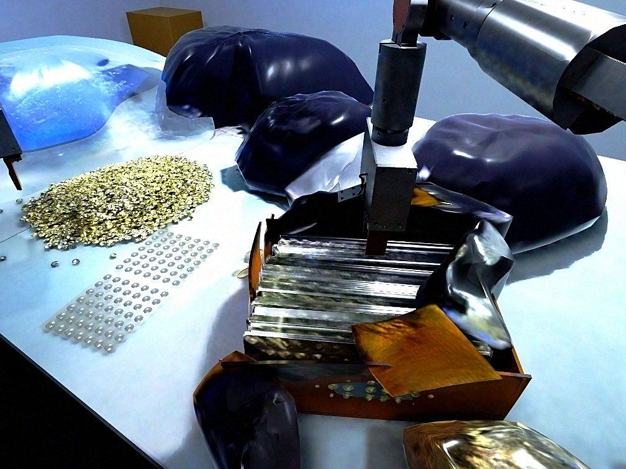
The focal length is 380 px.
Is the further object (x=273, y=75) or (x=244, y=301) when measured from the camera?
(x=273, y=75)

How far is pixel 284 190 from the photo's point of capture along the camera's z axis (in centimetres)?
87.2

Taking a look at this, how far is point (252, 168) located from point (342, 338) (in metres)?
0.564

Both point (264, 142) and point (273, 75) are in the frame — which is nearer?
point (264, 142)

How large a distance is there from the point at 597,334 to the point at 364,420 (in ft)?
1.313

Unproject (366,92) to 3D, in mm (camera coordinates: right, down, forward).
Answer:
(180, -481, 1304)

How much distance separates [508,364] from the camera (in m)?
0.447

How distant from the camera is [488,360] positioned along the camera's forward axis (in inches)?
16.46

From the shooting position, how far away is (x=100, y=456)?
3.747 feet

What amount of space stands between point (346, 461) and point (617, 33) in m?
0.456

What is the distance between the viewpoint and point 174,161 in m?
1.016

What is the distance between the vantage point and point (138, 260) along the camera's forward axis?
2.309 feet

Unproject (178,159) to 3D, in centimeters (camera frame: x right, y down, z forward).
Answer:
(-35.9, -20.0, 102.7)

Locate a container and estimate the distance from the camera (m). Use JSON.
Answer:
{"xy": [259, 412], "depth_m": 0.389}

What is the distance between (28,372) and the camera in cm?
135.8

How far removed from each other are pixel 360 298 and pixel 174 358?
11.22 inches

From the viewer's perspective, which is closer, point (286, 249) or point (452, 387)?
point (452, 387)

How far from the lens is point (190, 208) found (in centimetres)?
85.4
